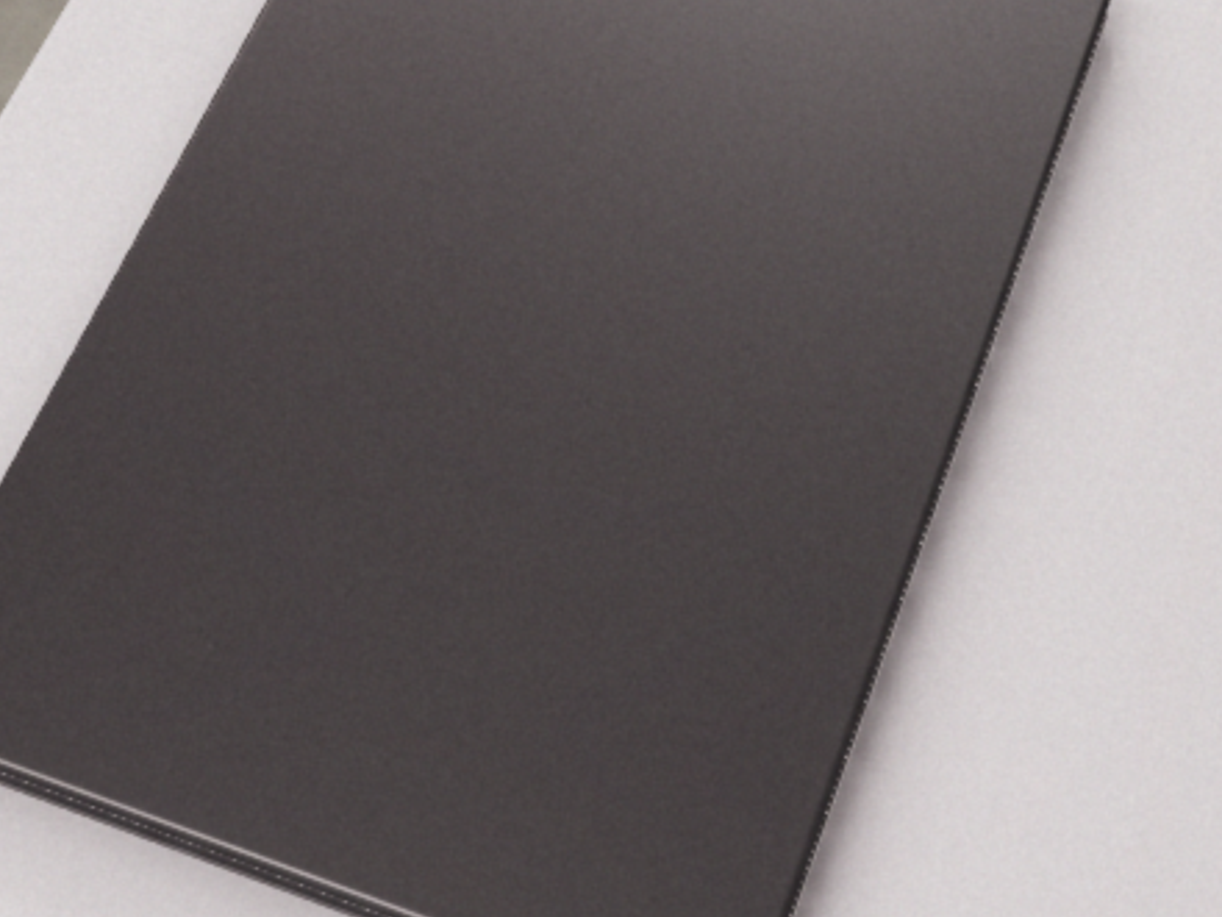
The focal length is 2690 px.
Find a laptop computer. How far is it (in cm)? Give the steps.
Position in the image: (356, 376)
Edges: (130, 247), (930, 527)
Size in pixels = √((930 − 130)² + (527 − 247)²) = 848 px
Real size ≈ 22.9 cm
Depth = focal length × real size / size in pixels = 2690 × 22.9 / 848 = 72.6 cm
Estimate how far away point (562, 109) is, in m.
0.755
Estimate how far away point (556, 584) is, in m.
0.678
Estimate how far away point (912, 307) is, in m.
0.717
